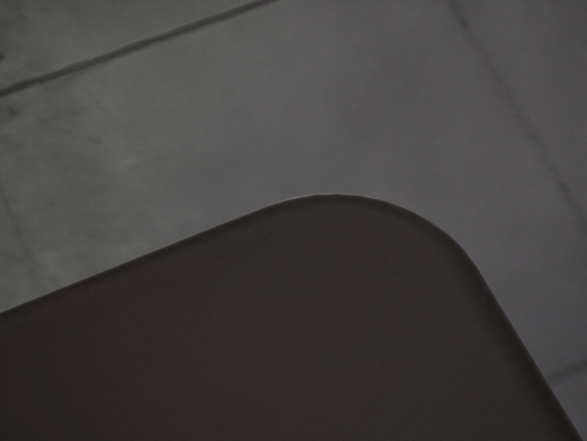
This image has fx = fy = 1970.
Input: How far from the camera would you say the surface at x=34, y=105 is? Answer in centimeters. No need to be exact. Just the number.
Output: 151
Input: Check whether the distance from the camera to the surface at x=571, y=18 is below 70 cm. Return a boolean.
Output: false
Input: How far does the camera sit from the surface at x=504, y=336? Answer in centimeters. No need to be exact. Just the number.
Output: 56
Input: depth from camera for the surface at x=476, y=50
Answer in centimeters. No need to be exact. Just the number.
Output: 153
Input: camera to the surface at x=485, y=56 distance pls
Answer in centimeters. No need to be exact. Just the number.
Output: 153
